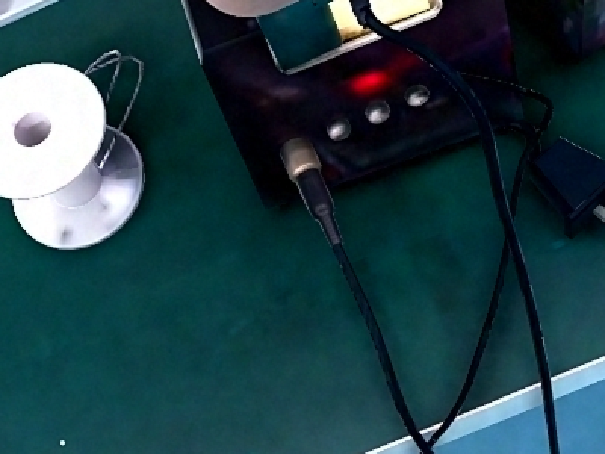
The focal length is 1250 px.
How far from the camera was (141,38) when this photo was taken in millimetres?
654

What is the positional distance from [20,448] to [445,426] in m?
0.197

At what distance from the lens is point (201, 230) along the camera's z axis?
0.602m

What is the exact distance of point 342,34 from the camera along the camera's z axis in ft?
1.622

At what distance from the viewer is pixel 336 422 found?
551 mm

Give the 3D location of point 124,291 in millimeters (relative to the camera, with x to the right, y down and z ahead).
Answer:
(-86, 31, 597)

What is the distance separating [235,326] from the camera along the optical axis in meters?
0.579

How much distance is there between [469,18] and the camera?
53.1 centimetres

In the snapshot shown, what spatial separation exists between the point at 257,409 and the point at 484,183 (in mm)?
147

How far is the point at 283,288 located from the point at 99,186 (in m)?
0.110

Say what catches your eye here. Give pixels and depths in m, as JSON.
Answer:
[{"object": "white solder spool", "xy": [50, 153], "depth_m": 0.562}, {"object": "black power plug", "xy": [567, 167], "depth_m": 0.558}, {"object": "soldering iron cord", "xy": [525, 280], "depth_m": 0.489}]

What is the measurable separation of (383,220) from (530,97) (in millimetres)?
90

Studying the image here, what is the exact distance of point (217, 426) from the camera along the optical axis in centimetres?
56.1

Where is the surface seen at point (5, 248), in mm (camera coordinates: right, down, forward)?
(-149, 11, 619)

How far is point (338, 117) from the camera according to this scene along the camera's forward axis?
0.557 m
